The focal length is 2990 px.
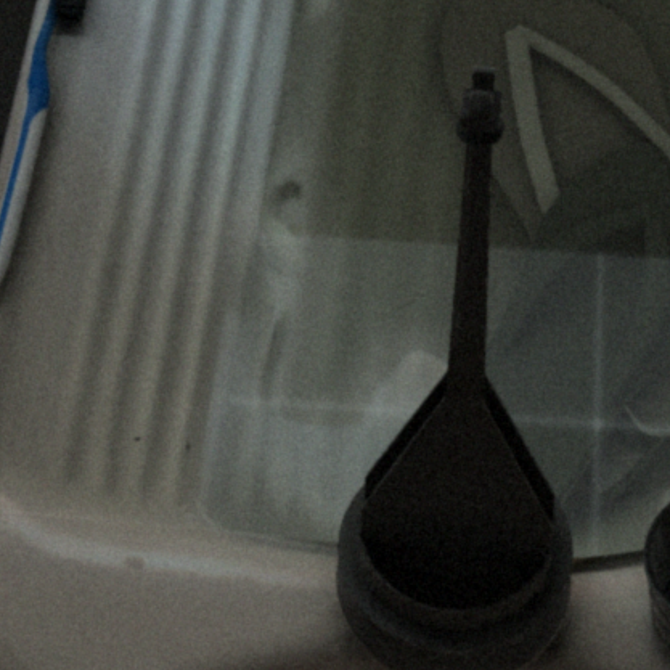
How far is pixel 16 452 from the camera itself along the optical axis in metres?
1.317

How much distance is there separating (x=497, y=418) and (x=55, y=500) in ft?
0.814

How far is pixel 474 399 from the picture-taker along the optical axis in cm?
112.4

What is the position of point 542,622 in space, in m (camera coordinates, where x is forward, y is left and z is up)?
(1.229, -0.085, -0.118)

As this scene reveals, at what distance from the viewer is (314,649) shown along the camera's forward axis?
125.8cm

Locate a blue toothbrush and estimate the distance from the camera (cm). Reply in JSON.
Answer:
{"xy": [18, 179], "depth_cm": 137.6}

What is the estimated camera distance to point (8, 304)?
135.3 centimetres

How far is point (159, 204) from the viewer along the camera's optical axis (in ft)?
4.655

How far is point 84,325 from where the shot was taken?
136.5 cm

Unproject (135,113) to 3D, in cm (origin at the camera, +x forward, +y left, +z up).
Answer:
(143.3, 9.5, 10.6)

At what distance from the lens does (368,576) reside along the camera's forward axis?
121.8cm

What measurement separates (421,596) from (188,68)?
0.341 meters

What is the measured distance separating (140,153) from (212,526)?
0.621 feet

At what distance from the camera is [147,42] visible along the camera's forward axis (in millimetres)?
1455
